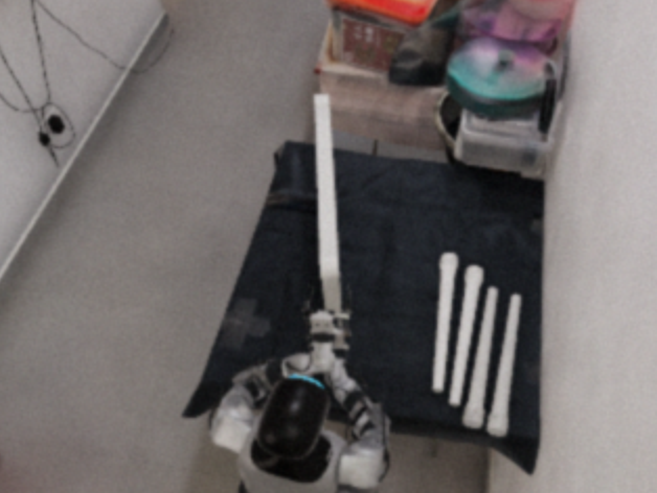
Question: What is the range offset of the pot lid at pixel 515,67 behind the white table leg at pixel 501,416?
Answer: 0.36 meters

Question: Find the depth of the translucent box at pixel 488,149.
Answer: 1.94 meters

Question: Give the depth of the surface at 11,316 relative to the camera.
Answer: 2.76 meters

